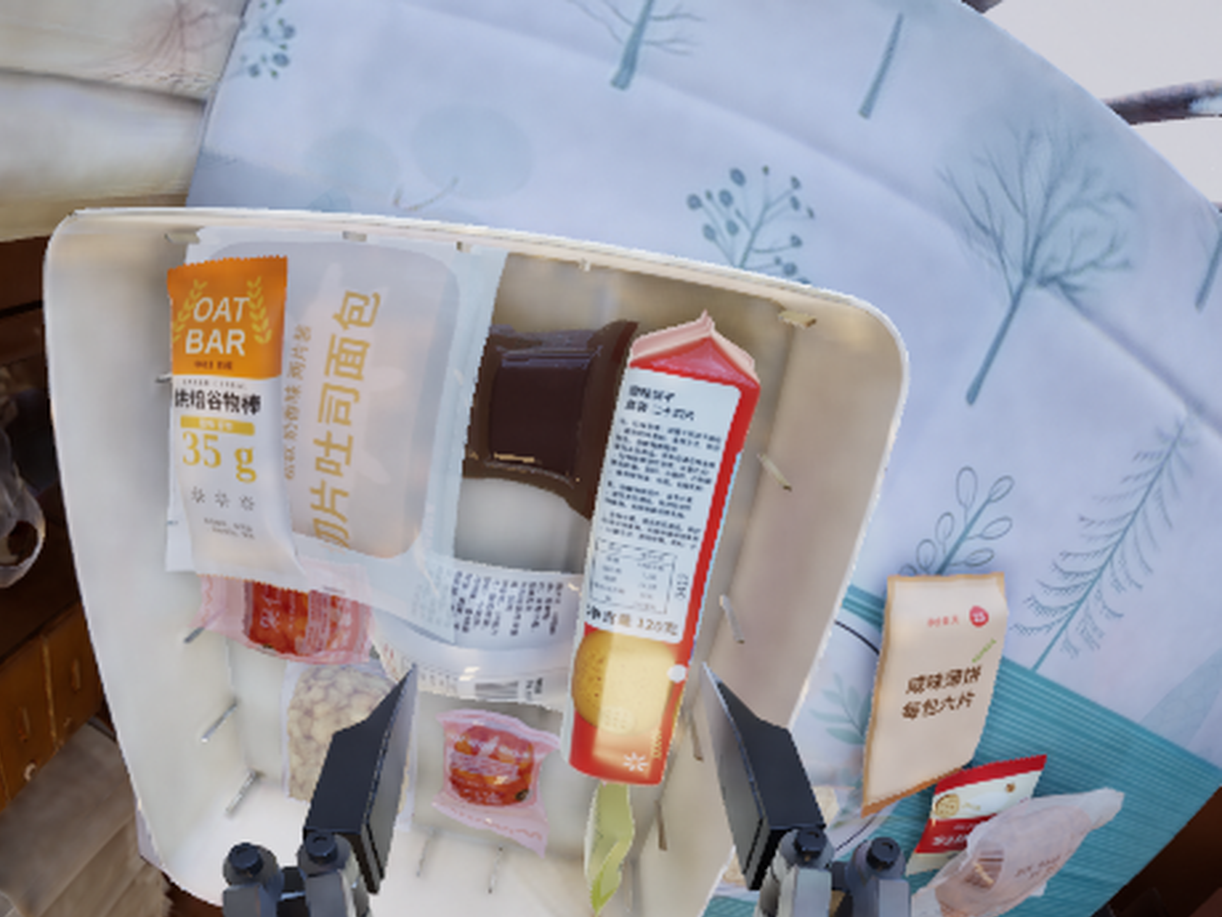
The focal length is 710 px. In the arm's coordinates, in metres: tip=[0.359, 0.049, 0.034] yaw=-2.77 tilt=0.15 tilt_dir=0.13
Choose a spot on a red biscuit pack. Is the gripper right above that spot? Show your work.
Red biscuit pack: at (641, 594)
Going straight down, the gripper lands at: (591, 508)
Offset right in the picture ≈ 0.019 m
Offset up in the picture ≈ -0.005 m
Picture right, in the arm's axes = (cos(yaw), sin(yaw)) = (cos(-2.77), sin(-2.77)) = (-0.932, -0.363)
Picture up, in the arm's axes = (-sin(yaw), cos(yaw)) = (0.363, -0.932)
Move = offset right × picture right + offset up × picture up = 0.019 × (-0.932, -0.363) + (-0.005) × (0.363, -0.932) = (-0.020, -0.002) m
Target = tip + move = (0.359, 0.049) + (-0.020, -0.002) = (0.339, 0.047) m
Distance to move = √((-0.020)² + (-0.002)²) = 0.02010 m
Lined up (within 0.02 m)? 0.02010 ≥ 0.02, so no
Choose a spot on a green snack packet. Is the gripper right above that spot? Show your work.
Green snack packet: at (604, 817)
Going straight down, the gripper lands at: (591, 508)
Offset right in the picture ≈ 0.014 m
Offset up in the picture ≈ -0.138 m
Picture right, in the arm's axes = (cos(yaw), sin(yaw)) = (cos(-2.77), sin(-2.77)) = (-0.932, -0.363)
Picture up, in the arm's axes = (-sin(yaw), cos(yaw)) = (0.363, -0.932)
Move = offset right × picture right + offset up × picture up = 0.014 × (-0.932, -0.363) + (-0.138) × (0.363, -0.932) = (-0.063, 0.124) m
Target = tip + move = (0.359, 0.049) + (-0.063, 0.124) = (0.296, 0.173) m
Distance to move = √((-0.063)² + 0.124²) = 0.139 m
Lined up (within 0.02 m)? 0.139 ≥ 0.02, so no
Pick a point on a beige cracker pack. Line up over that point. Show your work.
Beige cracker pack: at (947, 716)
Going straight down, the gripper lands at: (591, 508)
Offset right in the picture ≈ 0.168 m
Offset up in the picture ≈ -0.090 m
Picture right, in the arm's axes = (cos(yaw), sin(yaw)) = (cos(-2.77), sin(-2.77)) = (-0.932, -0.363)
Picture up, in the arm's axes = (-sin(yaw), cos(yaw)) = (0.363, -0.932)
Move = offset right × picture right + offset up × picture up = 0.168 × (-0.932, -0.363) + (-0.090) × (0.363, -0.932) = (-0.189, 0.023) m
Target = tip + move = (0.359, 0.049) + (-0.189, 0.023) = (0.170, 0.072) m
Distance to move = √((-0.189)² + 0.023²) = 0.190 m
Lined up before moving (within 0.02 m)? 0.190 ≥ 0.02, so no
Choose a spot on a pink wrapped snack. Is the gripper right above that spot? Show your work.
Pink wrapped snack: at (495, 798)
Going straight down, the gripper lands at: (591, 508)
Offset right in the picture ≈ -0.037 m
Offset up in the picture ≈ -0.142 m
Picture right, in the arm's axes = (cos(yaw), sin(yaw)) = (cos(-2.77), sin(-2.77)) = (-0.932, -0.363)
Picture up, in the arm's axes = (-sin(yaw), cos(yaw)) = (0.363, -0.932)
Move = offset right × picture right + offset up × picture up = -0.037 × (-0.932, -0.363) + (-0.142) × (0.363, -0.932) = (-0.017, 0.146) m
Target = tip + move = (0.359, 0.049) + (-0.017, 0.146) = (0.342, 0.195) m
Distance to move = √((-0.017)² + 0.146²) = 0.147 m
Lined up (within 0.02 m)? 0.147 ≥ 0.02, so no
